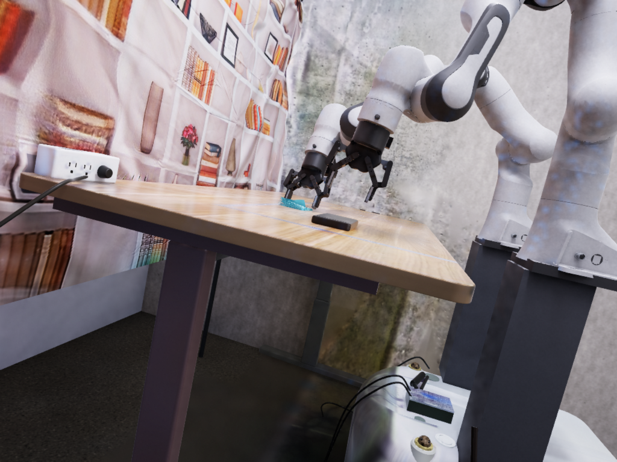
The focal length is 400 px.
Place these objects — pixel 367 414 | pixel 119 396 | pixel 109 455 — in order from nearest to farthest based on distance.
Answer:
pixel 367 414 < pixel 109 455 < pixel 119 396

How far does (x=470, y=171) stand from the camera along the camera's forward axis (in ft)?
6.114

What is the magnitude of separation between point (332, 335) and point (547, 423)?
1282 mm

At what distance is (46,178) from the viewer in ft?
2.100

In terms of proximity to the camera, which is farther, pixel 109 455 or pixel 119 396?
pixel 119 396

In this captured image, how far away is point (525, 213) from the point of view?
132.3cm

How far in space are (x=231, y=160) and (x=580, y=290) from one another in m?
1.133

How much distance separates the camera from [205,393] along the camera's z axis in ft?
5.418

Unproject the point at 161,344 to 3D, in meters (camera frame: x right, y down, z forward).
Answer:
(-0.236, 0.183, 0.639)

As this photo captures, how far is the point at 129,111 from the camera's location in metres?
0.865

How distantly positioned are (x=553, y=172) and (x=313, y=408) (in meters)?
1.326

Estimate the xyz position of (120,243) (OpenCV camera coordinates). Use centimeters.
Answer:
(-44.4, 3.1, 94.2)

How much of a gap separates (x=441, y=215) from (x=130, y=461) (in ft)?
5.148

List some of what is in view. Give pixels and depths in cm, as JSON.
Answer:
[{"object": "white power outlet box", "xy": [85, 160], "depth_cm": 70.2}, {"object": "black rectangular slab", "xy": [349, 225], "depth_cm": 82.0}]

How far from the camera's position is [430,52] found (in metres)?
1.872

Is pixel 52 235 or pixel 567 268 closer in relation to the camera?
pixel 52 235

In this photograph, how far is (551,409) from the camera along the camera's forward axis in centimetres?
85.4

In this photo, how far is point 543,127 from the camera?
1240mm
